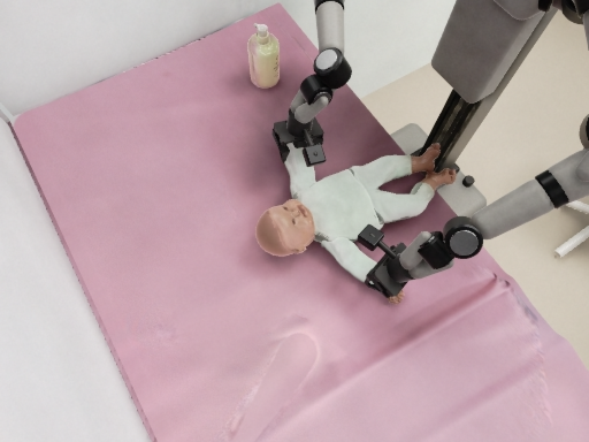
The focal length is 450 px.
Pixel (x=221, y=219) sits 42.1 in from the camera.
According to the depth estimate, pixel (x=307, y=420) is 34.8 in from the camera.
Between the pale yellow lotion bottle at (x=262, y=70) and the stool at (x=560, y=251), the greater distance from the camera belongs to the stool.
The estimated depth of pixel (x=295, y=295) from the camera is 39.4 in.
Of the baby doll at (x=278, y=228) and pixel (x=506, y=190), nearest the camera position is the baby doll at (x=278, y=228).
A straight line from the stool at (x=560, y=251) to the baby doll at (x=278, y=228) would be 56.0 in long.
